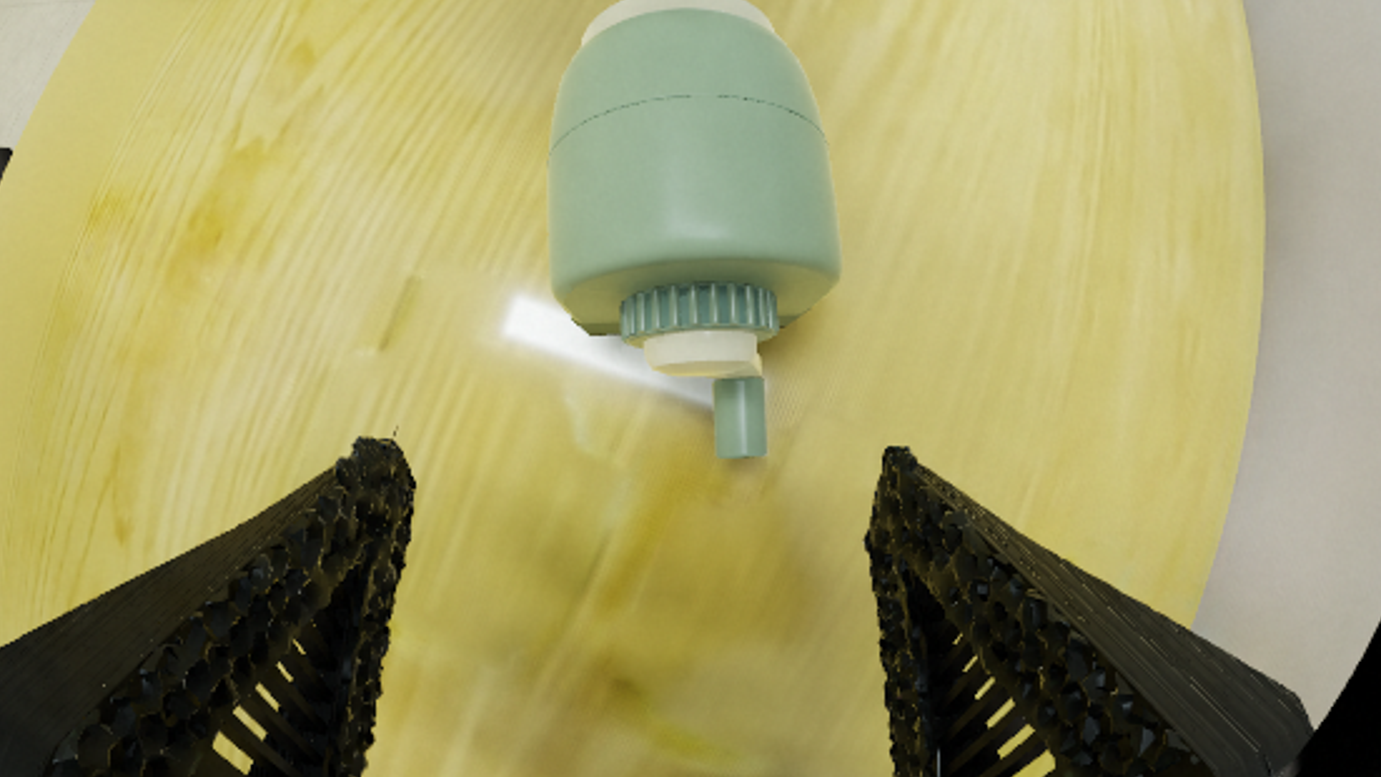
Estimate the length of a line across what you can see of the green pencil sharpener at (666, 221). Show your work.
Real size ≈ 5.7 cm
Edges: (547, 221), (839, 221)
Size in pixels = 839 - 547 = 292 px
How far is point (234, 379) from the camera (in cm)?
18.3
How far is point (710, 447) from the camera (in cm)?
17.4
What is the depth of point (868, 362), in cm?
17.5
